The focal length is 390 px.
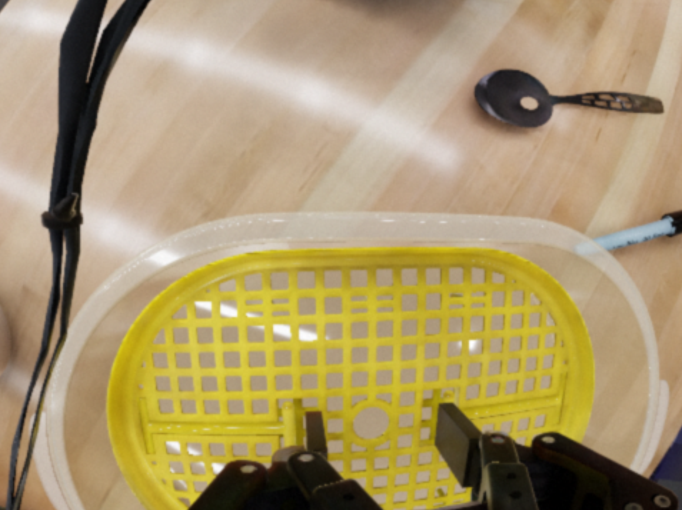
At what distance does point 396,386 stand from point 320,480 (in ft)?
0.241

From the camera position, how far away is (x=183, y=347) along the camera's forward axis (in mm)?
150

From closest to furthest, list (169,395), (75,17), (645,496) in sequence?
1. (75,17)
2. (645,496)
3. (169,395)

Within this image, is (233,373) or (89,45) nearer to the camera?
(89,45)

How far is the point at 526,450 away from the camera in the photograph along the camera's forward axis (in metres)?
0.113

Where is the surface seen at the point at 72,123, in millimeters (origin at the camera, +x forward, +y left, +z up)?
(60, 52, 28)

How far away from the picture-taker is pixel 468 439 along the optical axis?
0.121 metres

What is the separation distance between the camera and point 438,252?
157 mm

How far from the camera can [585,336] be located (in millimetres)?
161

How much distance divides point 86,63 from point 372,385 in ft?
0.498

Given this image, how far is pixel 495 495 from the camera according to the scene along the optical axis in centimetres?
7.8

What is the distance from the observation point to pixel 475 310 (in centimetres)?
16.5

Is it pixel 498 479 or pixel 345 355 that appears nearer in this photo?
pixel 498 479

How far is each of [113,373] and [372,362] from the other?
0.110 meters

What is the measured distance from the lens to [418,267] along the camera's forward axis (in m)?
0.161

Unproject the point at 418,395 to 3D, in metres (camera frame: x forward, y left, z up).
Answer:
(0.162, -0.035, -0.061)

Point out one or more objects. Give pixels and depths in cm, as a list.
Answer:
- translucent plastic tub (82,486): 10.3 cm
- yellow strainer (137,452): 14.7 cm
- dark metal utensil (495,100): 18.2 cm

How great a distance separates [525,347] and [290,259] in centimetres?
11.7
